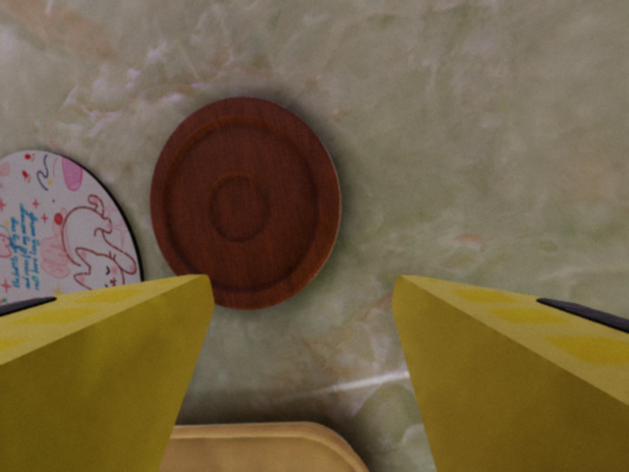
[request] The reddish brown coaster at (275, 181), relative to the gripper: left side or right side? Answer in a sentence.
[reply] The reddish brown coaster at (275, 181) is positioned to the gripper's left.
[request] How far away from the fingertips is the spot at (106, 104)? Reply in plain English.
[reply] Straight-line range from the fingertips to the spot at (106, 104): 18.2 cm.
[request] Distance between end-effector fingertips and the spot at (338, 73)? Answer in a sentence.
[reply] Measured at the fingertips, my distance to the spot at (338, 73) is 10.7 cm.
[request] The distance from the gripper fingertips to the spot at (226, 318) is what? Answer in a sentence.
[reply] Distance from the claw tips to the spot at (226, 318) is estimated at 8.7 cm.
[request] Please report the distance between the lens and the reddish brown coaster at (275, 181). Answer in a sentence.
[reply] The estimated depth of the reddish brown coaster at (275, 181) from the camera is 12.3 cm.
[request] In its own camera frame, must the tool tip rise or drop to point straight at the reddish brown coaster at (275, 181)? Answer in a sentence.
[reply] In the gripper's camera frame, the direction toward the reddish brown coaster at (275, 181) is up.
